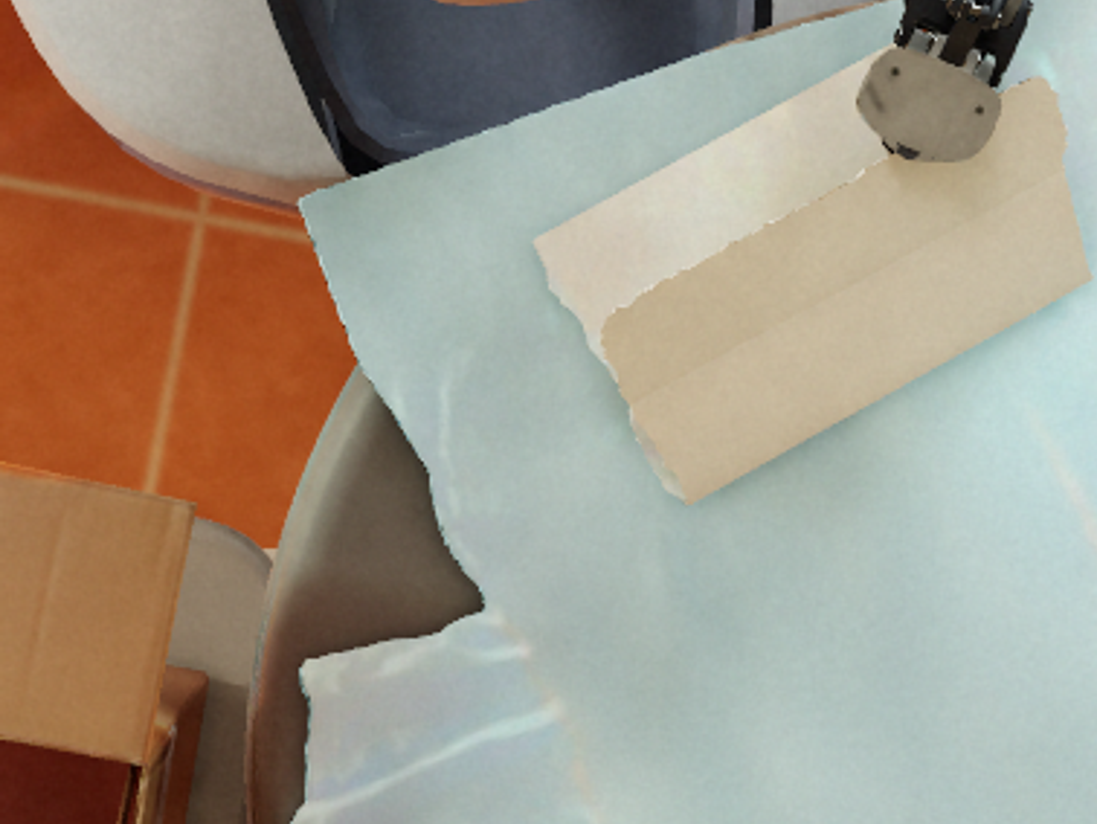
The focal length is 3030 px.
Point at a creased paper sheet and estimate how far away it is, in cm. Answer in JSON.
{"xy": [912, 256], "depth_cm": 139.0}
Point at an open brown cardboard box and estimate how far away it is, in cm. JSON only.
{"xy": [68, 587], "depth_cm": 133.5}
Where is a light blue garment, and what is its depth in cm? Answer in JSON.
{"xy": [634, 691], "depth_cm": 140.2}
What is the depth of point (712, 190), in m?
1.427
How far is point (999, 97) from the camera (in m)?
1.339
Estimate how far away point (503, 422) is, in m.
1.406
